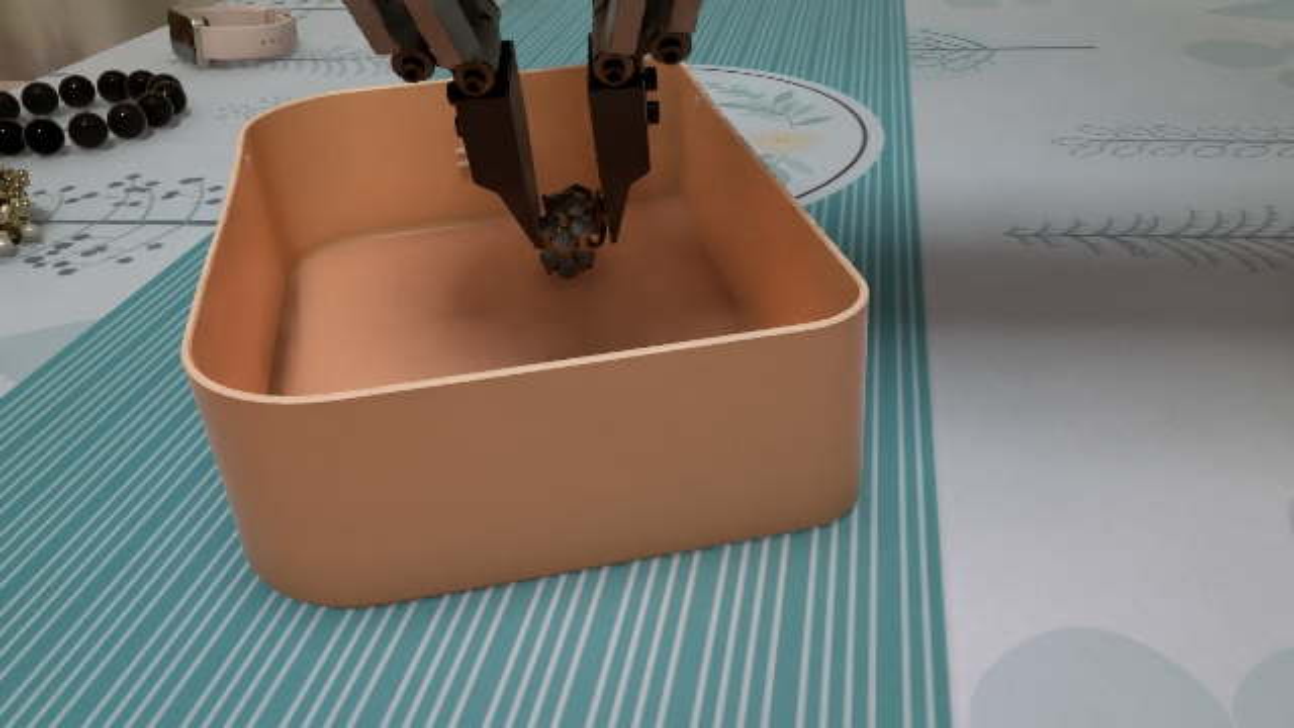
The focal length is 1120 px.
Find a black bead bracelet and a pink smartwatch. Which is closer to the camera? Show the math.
Black bead bracelet: pixel (150, 104), depth ≈ 47.5 cm
Pink smartwatch: pixel (253, 33), depth ≈ 56.3 cm
Comparison: 47.5 < 56.3
Answer: black bead bracelet
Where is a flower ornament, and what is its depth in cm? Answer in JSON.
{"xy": [583, 211], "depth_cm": 29.0}
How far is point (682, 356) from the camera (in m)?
0.197
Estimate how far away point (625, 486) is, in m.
0.208
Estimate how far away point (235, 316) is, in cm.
25.2
